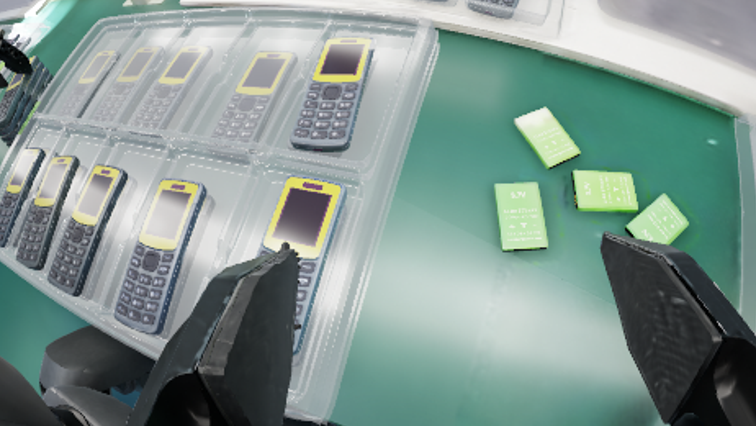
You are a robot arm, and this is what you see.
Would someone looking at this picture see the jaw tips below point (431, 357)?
No.
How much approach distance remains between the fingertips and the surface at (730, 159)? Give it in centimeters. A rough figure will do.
20 centimeters.
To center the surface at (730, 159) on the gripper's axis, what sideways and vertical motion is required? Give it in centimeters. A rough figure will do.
The sideways and vertical offset from the gripper's axis to the surface at (730, 159) is 30 centimeters to the right and 5 centimeters down.
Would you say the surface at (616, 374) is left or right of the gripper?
Right for the surface at (616, 374).
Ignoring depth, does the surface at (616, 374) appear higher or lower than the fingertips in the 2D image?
The surface at (616, 374) is lower in the 2D image.
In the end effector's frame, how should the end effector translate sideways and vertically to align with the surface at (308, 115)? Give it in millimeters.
The sideways and vertical offset from the gripper's axis to the surface at (308, 115) is 90 millimeters to the left and 20 millimeters down.
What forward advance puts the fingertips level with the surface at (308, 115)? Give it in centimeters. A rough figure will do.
Looks like 22 centimeters.
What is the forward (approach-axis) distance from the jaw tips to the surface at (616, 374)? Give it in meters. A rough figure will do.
Roughly 0.07 meters ahead of the tips.
